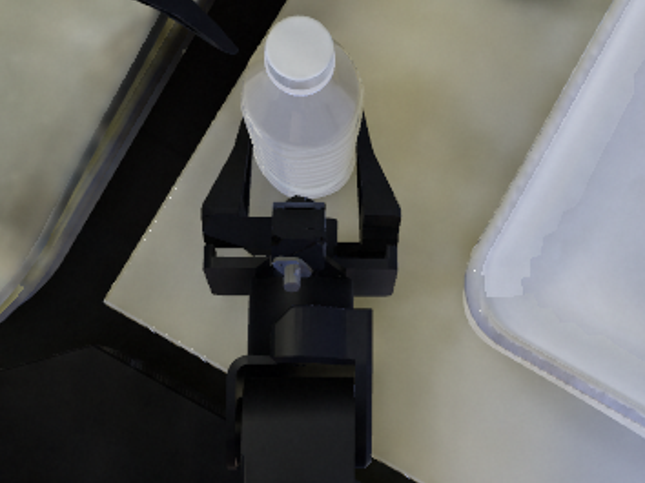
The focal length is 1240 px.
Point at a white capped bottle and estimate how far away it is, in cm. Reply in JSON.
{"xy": [307, 64], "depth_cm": 54.5}
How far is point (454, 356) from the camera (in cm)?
75.9
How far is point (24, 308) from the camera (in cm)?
134.2
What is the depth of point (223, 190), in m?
0.66
